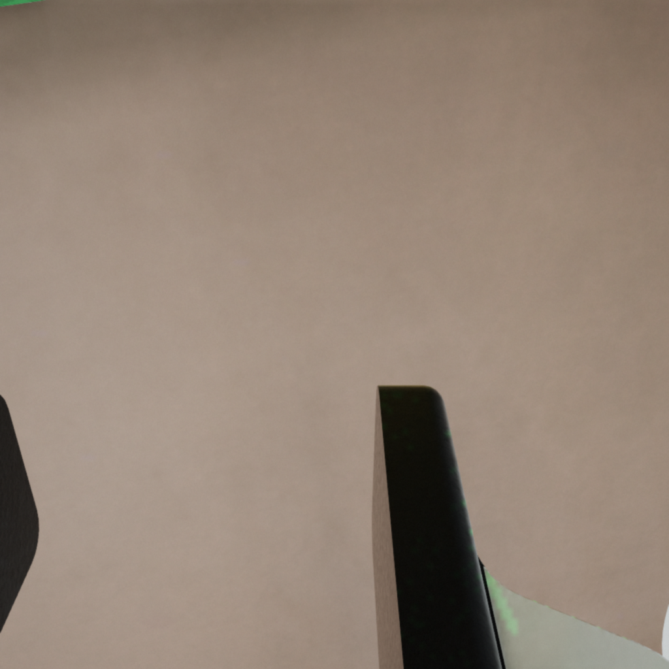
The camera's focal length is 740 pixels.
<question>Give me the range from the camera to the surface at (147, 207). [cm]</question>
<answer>about 27.6 cm</answer>
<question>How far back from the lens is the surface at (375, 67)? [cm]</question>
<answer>about 27.2 cm</answer>
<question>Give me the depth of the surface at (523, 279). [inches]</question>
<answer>about 13.1 in</answer>
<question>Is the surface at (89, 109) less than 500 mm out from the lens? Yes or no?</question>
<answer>yes</answer>
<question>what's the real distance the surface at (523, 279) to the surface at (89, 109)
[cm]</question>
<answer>about 19.4 cm</answer>
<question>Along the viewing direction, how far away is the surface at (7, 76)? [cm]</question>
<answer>about 24.4 cm</answer>
